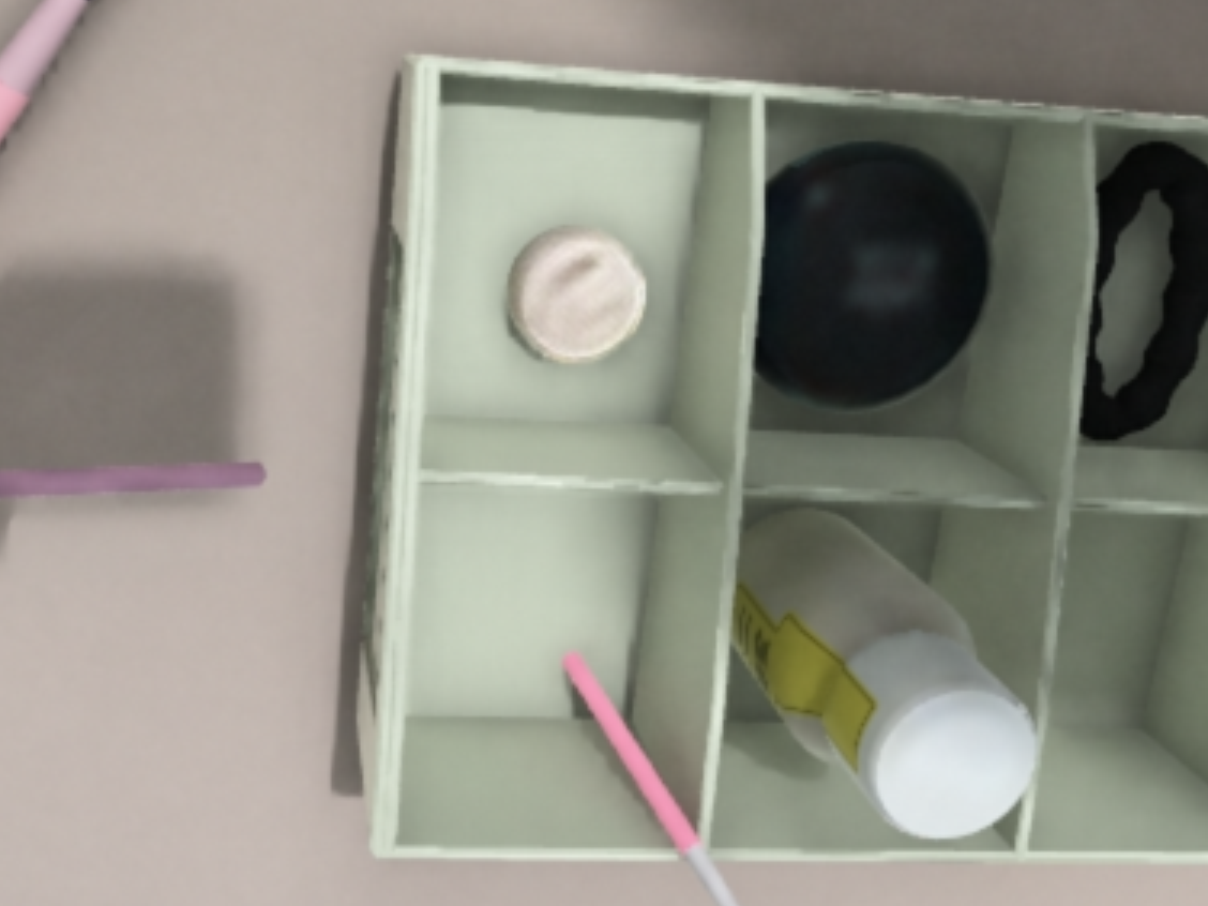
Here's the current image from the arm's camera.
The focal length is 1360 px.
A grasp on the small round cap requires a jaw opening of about 3.2cm.
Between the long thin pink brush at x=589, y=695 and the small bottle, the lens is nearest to the small bottle.
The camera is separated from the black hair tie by 32.3cm.
